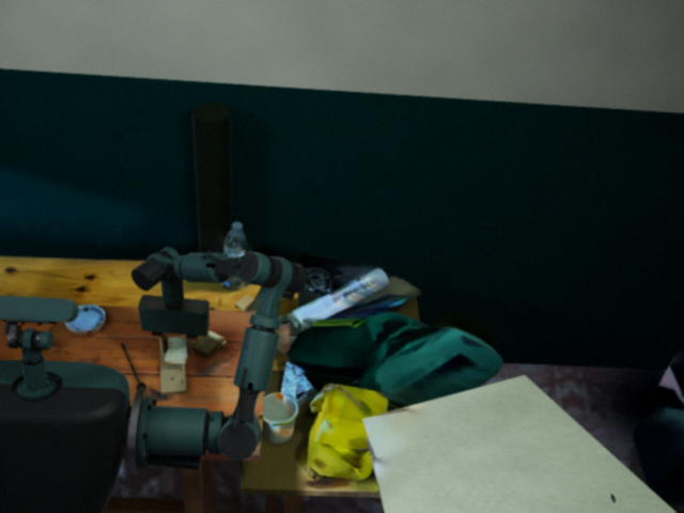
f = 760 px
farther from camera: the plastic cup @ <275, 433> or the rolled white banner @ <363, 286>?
rolled white banner
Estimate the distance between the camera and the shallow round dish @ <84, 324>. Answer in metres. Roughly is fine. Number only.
1.9
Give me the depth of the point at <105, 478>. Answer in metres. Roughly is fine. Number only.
1.5
